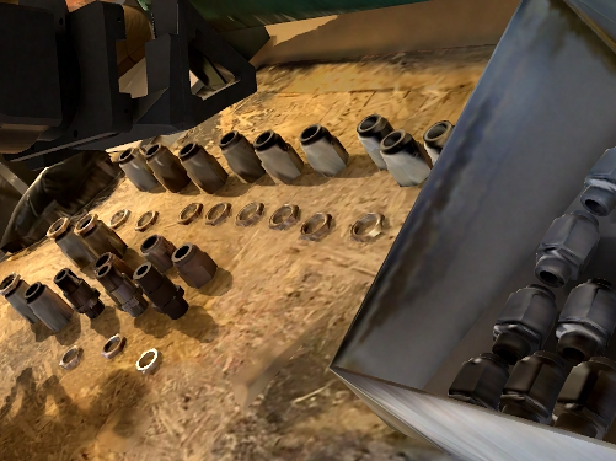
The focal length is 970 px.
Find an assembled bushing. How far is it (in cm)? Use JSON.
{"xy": [555, 253], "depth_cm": 53.2}
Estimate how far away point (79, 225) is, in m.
0.928
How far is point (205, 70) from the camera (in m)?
1.028
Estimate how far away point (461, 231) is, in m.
0.548
